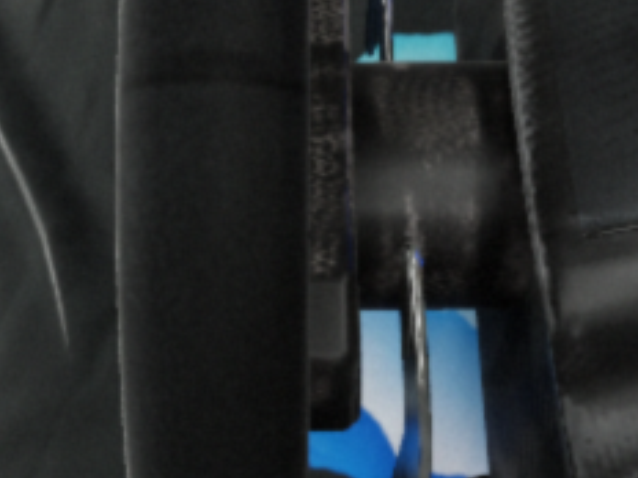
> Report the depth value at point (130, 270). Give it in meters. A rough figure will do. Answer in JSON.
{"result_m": 0.18}
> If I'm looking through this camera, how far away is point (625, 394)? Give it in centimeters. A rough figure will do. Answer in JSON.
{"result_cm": 25}
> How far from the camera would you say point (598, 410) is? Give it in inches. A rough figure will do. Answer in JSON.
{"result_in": 10}
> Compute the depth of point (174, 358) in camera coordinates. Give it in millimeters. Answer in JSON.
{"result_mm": 174}
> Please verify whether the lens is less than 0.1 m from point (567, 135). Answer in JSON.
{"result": false}
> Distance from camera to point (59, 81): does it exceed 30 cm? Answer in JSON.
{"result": true}
